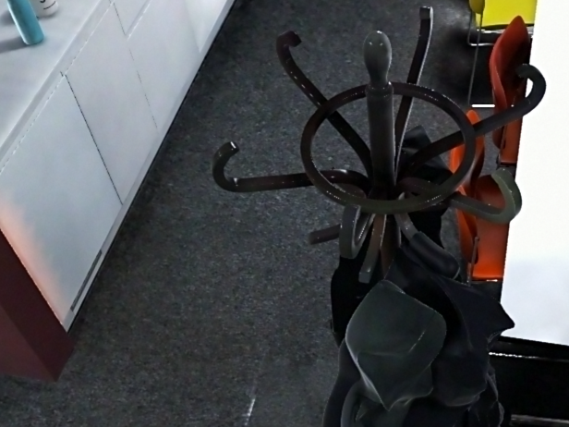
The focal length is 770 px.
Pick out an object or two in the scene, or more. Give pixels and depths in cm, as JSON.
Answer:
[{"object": "dark hanging cloth", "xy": [399, 375], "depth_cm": 131.2}, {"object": "dark coat stand", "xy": [383, 191], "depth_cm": 123.7}]

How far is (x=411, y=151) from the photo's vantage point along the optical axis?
1.44 m

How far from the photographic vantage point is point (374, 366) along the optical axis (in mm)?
1293

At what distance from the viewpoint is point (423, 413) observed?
1.52 meters

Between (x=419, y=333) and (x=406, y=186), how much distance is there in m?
0.23

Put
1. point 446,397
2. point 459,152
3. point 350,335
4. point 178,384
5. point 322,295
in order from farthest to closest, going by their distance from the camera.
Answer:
point 322,295 > point 178,384 > point 459,152 > point 446,397 > point 350,335

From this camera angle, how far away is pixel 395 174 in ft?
4.31

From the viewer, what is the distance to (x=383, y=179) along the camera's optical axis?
4.149ft

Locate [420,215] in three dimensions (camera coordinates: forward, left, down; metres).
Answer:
(1.504, -0.268, 0.005)

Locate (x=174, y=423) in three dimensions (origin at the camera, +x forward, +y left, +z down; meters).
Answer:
(2.738, 0.396, 0.755)

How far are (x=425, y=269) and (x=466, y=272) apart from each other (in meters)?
1.79

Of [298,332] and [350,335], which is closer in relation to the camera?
[350,335]

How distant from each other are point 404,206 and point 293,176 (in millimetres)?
198

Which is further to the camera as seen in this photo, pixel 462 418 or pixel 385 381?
pixel 462 418

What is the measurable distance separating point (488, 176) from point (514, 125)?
343 mm

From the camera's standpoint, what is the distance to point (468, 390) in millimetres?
1302

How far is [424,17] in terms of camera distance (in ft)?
4.18

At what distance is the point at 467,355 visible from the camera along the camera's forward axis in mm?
1231
